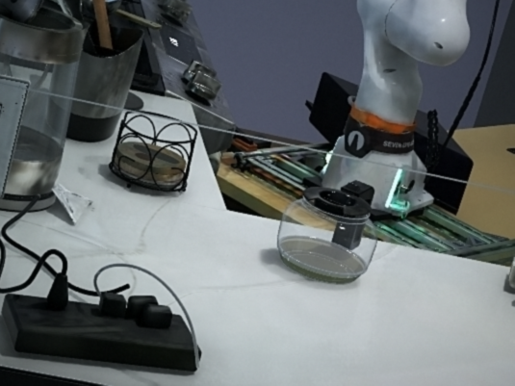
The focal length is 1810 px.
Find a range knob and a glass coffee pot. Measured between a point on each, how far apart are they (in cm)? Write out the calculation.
Range knob: at (178, 12), depth ≈ 349.7 cm
Glass coffee pot: at (344, 247), depth ≈ 229.8 cm
Difference in the image plane ≈ 45.7 cm
Depth difference = 349.7 − 229.8 = 119.9 cm
Straight-line distance = √(difference in the image plane² + depth difference²) = √(45.7² + 119.9²) = 128.3 cm
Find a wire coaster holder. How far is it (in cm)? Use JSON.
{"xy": [122, 126], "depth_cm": 253.3}
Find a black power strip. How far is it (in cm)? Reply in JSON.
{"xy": [144, 324], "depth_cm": 198.1}
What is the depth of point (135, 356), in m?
1.932
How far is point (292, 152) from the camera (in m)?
3.427
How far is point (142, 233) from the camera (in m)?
2.332
